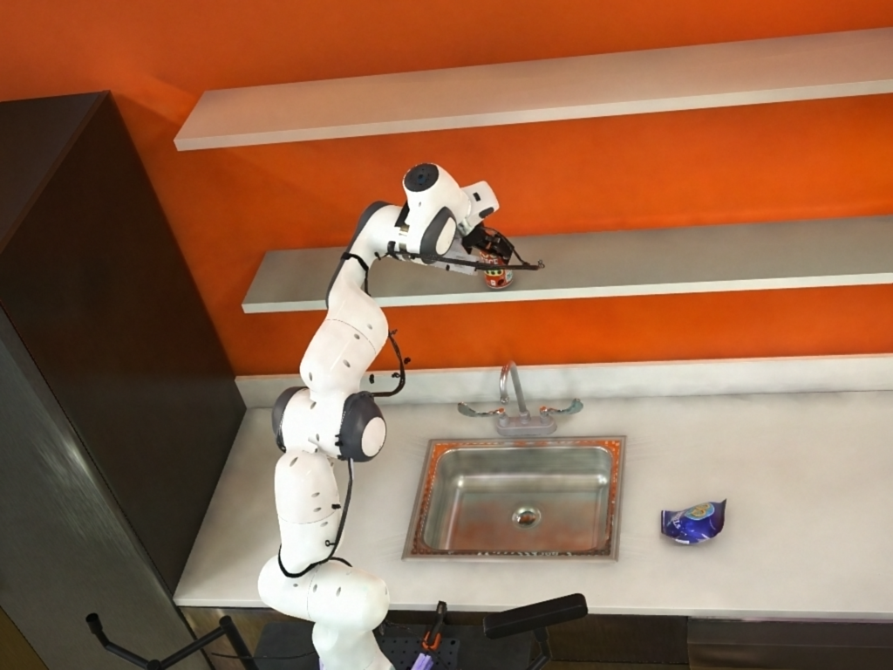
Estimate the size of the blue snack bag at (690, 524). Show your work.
True size ≈ 14.1 cm
Opposite edges: (661, 530), (724, 518)
Size in pixels = √((724 - 661)² + (530 - 518)²) = 64 px
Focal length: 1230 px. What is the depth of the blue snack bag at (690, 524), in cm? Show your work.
Depth = focal length · true size / size in pixels = 1230 · 14.1 / 64 = 271.0 cm
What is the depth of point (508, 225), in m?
2.682
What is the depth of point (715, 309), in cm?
275.0
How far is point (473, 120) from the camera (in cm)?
228.0
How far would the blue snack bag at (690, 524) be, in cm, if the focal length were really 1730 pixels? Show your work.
Depth = focal length · true size / size in pixels = 1730 · 14.1 / 64 = 381.1 cm
